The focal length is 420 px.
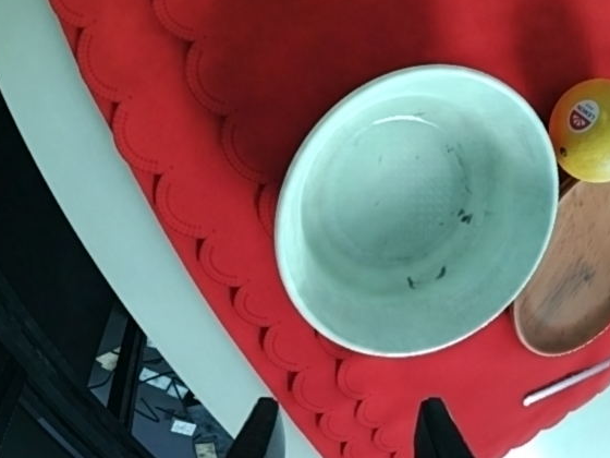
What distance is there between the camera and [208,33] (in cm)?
16.0

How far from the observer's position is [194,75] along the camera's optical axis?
0.537 ft

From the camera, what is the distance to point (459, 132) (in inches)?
7.43

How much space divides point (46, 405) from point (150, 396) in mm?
991

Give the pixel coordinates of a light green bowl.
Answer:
(374, 191)

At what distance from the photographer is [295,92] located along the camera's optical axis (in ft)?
0.59

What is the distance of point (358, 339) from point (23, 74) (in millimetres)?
196

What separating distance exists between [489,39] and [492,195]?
0.08 meters

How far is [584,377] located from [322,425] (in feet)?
0.82

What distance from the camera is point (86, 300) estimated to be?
23.72 inches

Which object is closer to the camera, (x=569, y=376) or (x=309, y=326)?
(x=309, y=326)

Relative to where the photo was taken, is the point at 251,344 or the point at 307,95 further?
the point at 251,344

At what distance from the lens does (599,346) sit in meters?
0.30

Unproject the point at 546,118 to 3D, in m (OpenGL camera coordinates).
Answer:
(0.136, 0.066, -0.208)

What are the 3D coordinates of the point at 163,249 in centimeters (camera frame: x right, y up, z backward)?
(-6.9, -0.9, -19.9)

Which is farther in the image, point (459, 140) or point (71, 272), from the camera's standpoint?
point (71, 272)

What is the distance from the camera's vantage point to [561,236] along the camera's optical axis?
0.777ft

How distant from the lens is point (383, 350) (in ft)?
0.59
